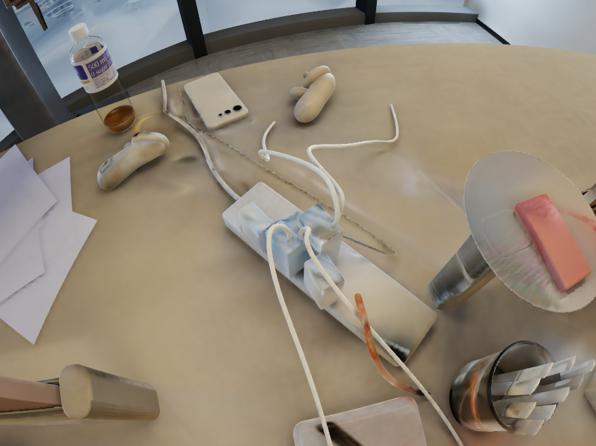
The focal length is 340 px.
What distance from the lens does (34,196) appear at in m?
0.468

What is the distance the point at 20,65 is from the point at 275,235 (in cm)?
95.0

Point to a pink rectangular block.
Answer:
(553,249)

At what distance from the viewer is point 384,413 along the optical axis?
10.75 inches

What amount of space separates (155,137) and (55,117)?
2.361 feet

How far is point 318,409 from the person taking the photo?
0.812 feet

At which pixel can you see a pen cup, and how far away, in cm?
(521,356), 27.9 cm

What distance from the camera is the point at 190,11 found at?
1729 mm

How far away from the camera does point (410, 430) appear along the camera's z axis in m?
0.262

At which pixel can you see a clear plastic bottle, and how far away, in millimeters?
(111,103), 483 millimeters

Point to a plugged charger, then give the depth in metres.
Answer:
(249, 224), 0.351 metres

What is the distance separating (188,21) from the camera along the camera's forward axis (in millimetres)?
1781

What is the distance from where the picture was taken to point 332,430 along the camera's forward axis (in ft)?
0.873

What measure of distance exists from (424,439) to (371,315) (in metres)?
0.142

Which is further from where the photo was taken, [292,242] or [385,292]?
[385,292]

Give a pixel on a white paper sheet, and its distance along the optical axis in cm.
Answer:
(19,206), 45.8 cm

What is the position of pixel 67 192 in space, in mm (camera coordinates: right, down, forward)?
(-387, -55, 474)

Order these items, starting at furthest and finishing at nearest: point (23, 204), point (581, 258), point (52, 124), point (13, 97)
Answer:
point (52, 124), point (13, 97), point (23, 204), point (581, 258)

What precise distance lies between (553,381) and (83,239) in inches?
24.19

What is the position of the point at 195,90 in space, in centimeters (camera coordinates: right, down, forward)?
(-19.2, -25.3, 58.3)

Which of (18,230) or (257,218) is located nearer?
(257,218)

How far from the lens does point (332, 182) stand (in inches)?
11.80
